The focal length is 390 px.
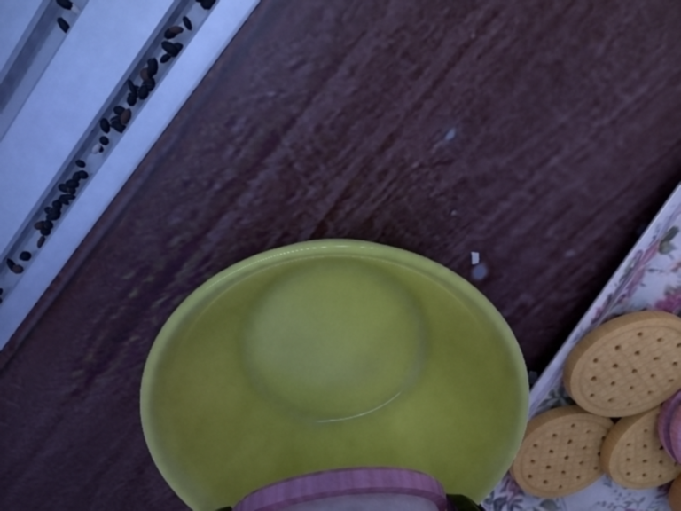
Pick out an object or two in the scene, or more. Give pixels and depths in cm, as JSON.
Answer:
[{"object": "big tan round cookie", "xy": [609, 373], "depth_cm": 15.6}]

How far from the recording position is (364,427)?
0.558 ft

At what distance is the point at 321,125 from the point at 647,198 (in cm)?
12.6

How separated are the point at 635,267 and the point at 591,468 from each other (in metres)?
0.101

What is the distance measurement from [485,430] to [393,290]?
5.8cm

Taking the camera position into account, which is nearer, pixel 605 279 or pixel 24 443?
pixel 605 279

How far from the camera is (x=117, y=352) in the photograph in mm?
167

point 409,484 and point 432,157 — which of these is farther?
point 432,157

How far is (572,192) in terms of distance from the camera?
14.8cm

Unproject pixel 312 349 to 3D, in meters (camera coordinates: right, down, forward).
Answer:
(-0.012, 0.039, 0.163)

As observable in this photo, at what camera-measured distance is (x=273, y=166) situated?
14.3cm

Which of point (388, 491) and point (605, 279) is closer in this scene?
point (388, 491)

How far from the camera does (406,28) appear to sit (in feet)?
0.423

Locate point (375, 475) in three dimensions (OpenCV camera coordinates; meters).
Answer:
(0.006, 0.040, 0.072)

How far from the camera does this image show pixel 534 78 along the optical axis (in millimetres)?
135

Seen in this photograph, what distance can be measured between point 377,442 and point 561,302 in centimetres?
9.7

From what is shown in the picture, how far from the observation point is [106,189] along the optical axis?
5.66 inches

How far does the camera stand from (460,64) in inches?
5.23
